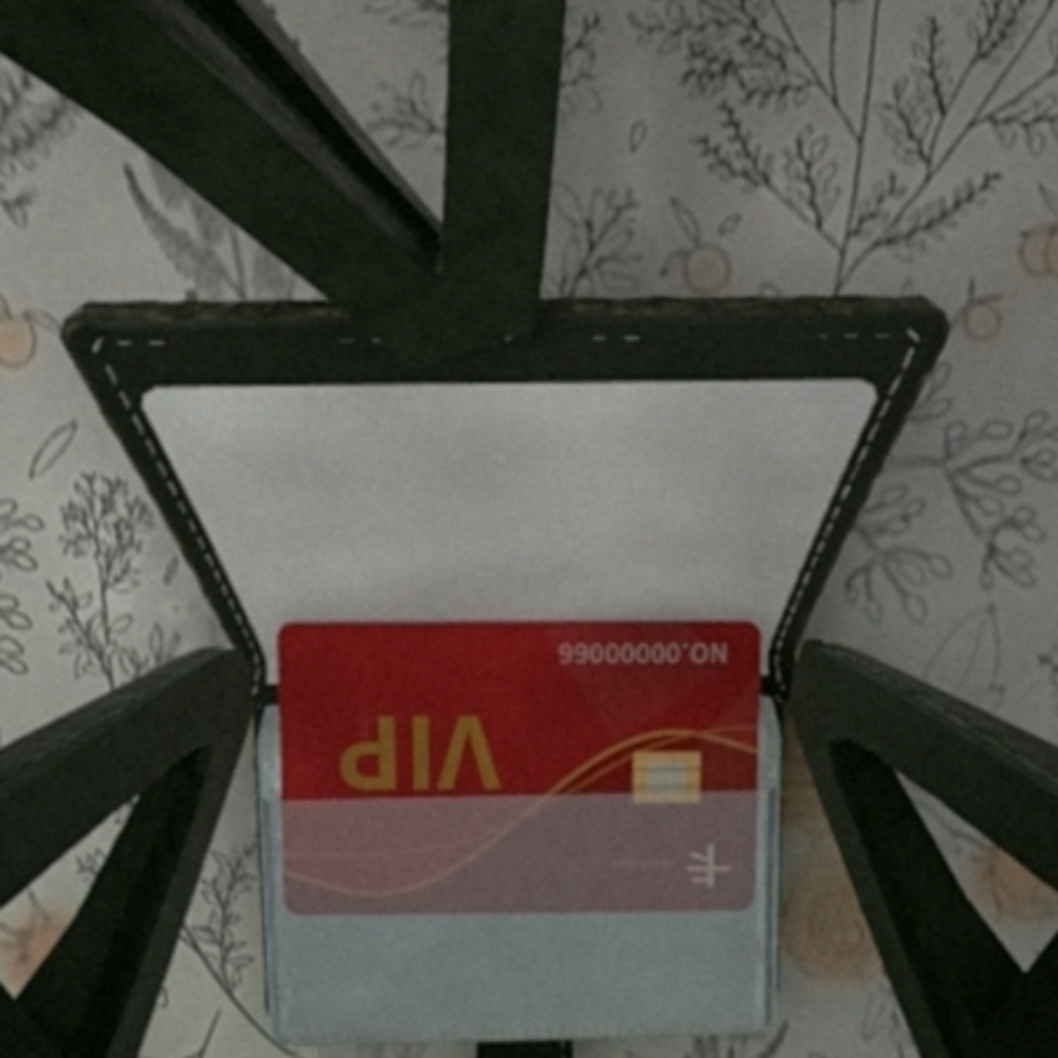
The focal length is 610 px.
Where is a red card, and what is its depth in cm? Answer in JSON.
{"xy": [506, 675], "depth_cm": 10.7}
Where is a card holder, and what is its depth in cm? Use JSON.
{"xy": [607, 907], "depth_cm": 11.0}
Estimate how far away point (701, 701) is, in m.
0.108
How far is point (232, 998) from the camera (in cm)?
12.8
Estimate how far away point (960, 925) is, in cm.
7.4
